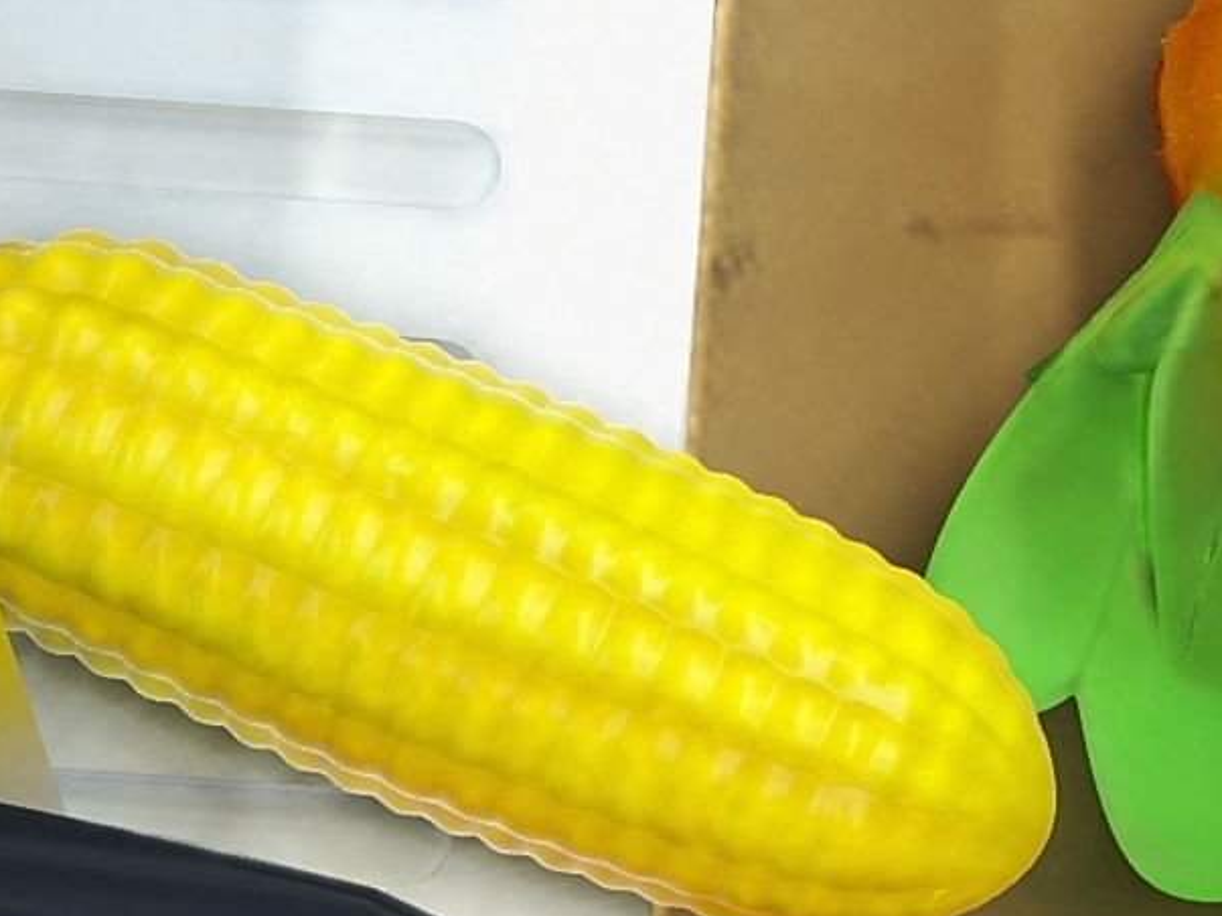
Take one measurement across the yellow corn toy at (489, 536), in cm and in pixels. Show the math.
Actual span ≈ 3.2 cm
Edges: (379, 798), (549, 396)
Span in the image = √((549 − 379)² + (798 − 396)²) = 436 px
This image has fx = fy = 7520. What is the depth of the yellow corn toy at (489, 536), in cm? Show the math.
Distance = focal length × actual span ÷ span in the image = 7520 × 3.2 ÷ 436 = 55.2 cm
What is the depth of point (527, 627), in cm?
53.8
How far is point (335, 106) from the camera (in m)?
0.586
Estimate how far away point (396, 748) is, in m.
0.544
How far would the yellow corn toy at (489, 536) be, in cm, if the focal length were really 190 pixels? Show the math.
Distance = focal length × actual span ÷ span in the image = 190 × 3.2 ÷ 436 = 1.4 cm
